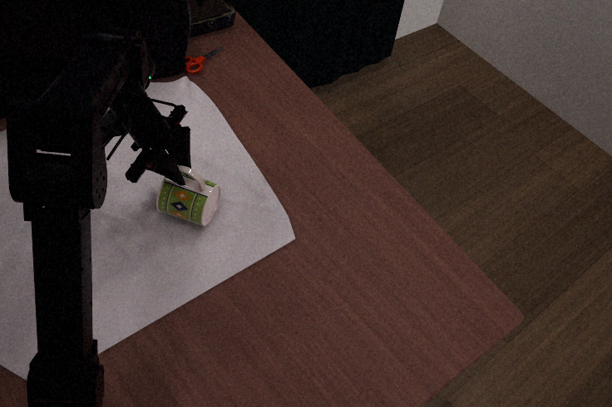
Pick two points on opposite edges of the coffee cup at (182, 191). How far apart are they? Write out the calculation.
Actual size ≈ 11.1 cm
Endpoints: (160, 184), (218, 204)
Apparent size = √((218 − 160)² + (204 − 184)²) = 61 px
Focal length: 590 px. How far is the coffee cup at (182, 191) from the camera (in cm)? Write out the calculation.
Distance from the camera = focal length × actual size ÷ apparent size = 590 × 11.1 ÷ 61 = 107.4 cm
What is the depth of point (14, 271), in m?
0.930
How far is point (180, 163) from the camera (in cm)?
99.4
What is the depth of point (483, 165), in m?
2.389
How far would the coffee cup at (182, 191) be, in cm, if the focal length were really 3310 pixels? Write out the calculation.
Distance from the camera = focal length × actual size ÷ apparent size = 3310 × 11.1 ÷ 61 = 602.3 cm
